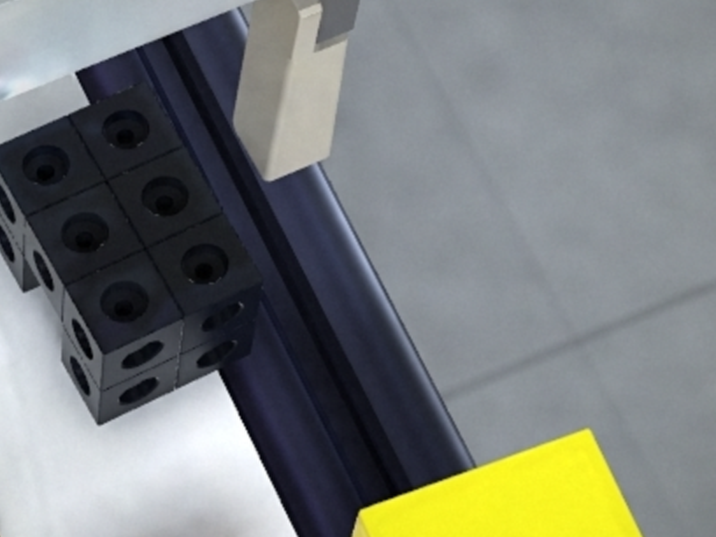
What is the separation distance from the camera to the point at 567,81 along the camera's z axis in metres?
1.93

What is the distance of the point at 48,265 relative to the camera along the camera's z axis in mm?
711

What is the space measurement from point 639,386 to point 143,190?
115.5 cm

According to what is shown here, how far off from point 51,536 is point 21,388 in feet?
0.12

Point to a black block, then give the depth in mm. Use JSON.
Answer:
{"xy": [107, 164], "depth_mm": 719}

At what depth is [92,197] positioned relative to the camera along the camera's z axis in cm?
71.5

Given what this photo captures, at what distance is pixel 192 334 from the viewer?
0.72m

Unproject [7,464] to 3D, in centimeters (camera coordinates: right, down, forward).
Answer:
(-7.8, 4.4, 72.9)

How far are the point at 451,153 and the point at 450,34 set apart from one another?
8.0 cm

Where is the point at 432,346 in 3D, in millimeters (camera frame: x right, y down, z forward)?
(42, 44, 1848)

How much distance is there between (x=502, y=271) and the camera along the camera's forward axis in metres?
1.87

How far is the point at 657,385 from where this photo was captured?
185.2 centimetres

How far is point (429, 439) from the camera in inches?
29.51

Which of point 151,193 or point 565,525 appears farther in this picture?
point 151,193

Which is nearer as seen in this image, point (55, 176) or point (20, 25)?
point (20, 25)

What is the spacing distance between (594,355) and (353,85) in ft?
0.71

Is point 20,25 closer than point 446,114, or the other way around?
point 20,25

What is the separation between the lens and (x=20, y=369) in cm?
74.0
